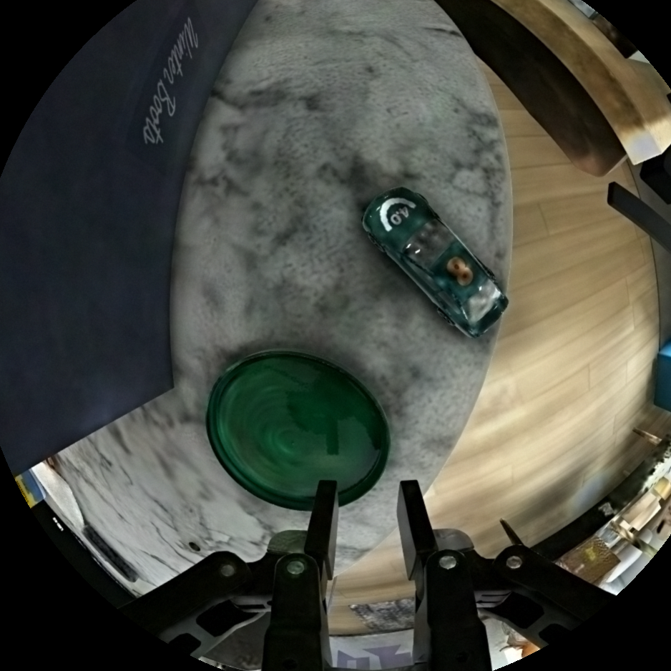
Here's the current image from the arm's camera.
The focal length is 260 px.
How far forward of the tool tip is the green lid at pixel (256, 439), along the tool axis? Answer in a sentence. The axial distance from the jaws to the green lid at pixel (256, 439) is 2.2 centimetres.
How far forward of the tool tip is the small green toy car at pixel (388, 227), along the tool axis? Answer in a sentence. The axial distance from the jaws to the small green toy car at pixel (388, 227) is 1.6 centimetres.
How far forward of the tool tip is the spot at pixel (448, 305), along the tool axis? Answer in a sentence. The axial distance from the jaws to the spot at pixel (448, 305) is 1.4 centimetres.
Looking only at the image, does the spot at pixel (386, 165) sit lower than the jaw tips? No.
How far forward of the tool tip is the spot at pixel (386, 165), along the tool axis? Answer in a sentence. The axial distance from the jaws to the spot at pixel (386, 165) is 2.9 centimetres.
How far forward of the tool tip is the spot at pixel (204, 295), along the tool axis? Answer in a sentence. The axial distance from the jaws to the spot at pixel (204, 295) is 2.8 centimetres.
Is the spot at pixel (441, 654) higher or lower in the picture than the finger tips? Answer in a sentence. In the picture, the spot at pixel (441, 654) appears lower than the finger tips.
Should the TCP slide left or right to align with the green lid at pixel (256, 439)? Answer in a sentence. In the photo, the green lid at pixel (256, 439) is found to the left of the gripper.
